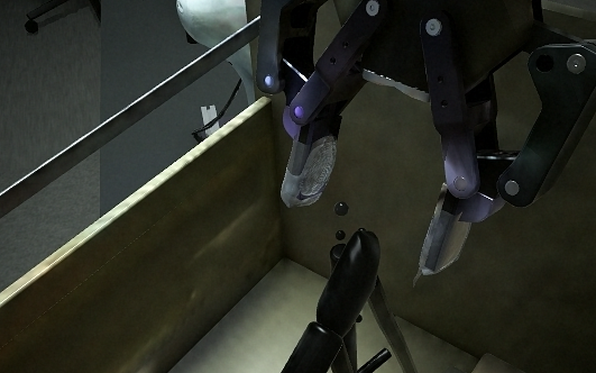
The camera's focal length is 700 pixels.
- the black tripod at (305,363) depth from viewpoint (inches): 11.4
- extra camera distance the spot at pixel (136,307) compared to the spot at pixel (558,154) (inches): 9.8
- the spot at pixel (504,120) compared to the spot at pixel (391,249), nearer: spot at pixel (504,120)
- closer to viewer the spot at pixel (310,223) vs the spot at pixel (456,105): spot at pixel (456,105)
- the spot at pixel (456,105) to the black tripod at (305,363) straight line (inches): 4.9
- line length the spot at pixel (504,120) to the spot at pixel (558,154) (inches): 6.9
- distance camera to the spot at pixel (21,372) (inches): 16.3
